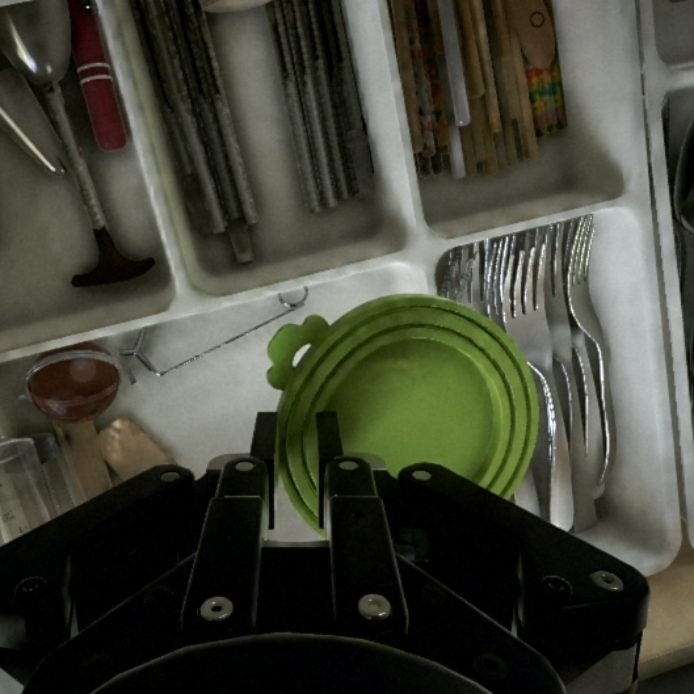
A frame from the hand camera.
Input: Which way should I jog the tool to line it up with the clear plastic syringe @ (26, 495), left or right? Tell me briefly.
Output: Left.
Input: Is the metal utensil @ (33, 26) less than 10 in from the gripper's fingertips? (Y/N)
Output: Y
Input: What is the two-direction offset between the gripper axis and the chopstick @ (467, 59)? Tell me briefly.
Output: It needs 3.5 in to the right and 5.8 in up.
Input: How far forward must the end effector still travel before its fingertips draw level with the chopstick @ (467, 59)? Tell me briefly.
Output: 5.8 in from the fingertips.
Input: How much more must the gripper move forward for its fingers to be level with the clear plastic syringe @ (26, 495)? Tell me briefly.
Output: 2.3 in or so.
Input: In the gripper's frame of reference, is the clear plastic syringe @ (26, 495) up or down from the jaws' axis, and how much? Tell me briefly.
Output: Go 2.1 in down.
